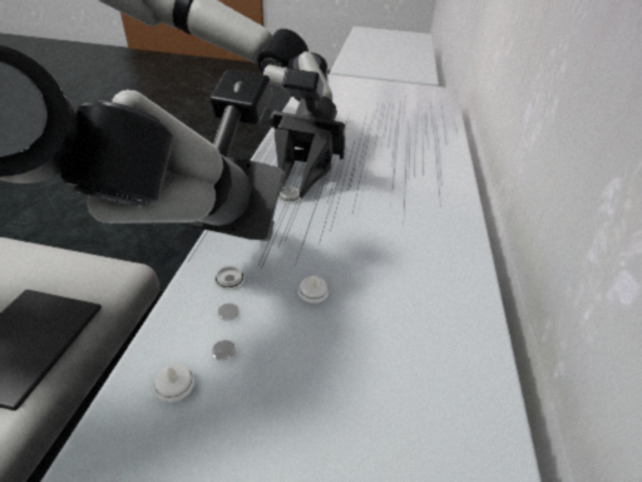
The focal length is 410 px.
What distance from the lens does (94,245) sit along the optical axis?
1.130m

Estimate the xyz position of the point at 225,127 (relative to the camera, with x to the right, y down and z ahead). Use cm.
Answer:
(-7.9, -9.4, 34.2)

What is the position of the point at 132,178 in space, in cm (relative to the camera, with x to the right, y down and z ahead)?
(-11.4, -3.7, 24.9)

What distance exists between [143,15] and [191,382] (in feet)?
1.855

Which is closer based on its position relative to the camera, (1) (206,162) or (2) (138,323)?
(1) (206,162)

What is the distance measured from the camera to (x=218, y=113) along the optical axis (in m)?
0.359

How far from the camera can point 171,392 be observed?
12.35 inches

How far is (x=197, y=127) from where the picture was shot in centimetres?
173.0

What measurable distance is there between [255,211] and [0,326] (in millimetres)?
589

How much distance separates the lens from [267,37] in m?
0.623

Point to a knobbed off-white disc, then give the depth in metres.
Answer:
[314, 289], 0.405 metres

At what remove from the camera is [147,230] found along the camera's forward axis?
119.2 cm

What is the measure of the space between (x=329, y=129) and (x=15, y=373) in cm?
58.1

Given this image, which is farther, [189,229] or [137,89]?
[137,89]

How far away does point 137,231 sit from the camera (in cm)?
118.5

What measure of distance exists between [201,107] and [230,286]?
168.6 centimetres

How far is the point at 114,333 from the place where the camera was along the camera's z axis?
2.353 ft

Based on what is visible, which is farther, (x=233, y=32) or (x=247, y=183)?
(x=233, y=32)
